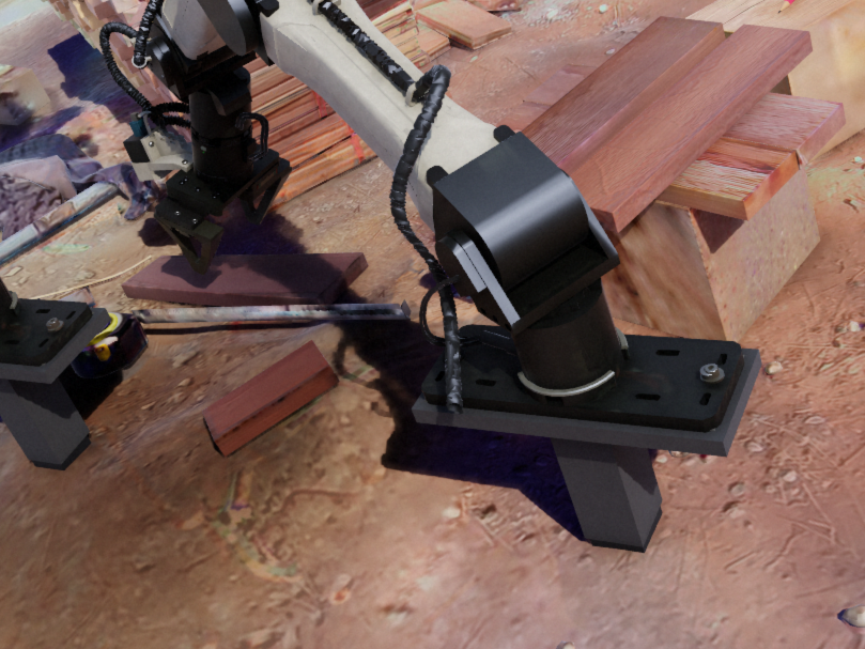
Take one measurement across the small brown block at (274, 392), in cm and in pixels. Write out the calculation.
Actual size ≈ 11.3 cm
Edge pixels: (211, 434), (326, 360)
Size in the image = √((326 - 211)² + (434 - 360)²) = 137 px
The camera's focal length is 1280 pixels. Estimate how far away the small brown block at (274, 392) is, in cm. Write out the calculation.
Depth = focal length × actual size / size in the image = 1280 × 11.3 / 137 = 105.6 cm
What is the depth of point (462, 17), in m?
1.663
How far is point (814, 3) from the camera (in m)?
1.160
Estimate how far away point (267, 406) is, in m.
1.059
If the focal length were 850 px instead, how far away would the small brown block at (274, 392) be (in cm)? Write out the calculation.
Depth = focal length × actual size / size in the image = 850 × 11.3 / 137 = 70.1 cm
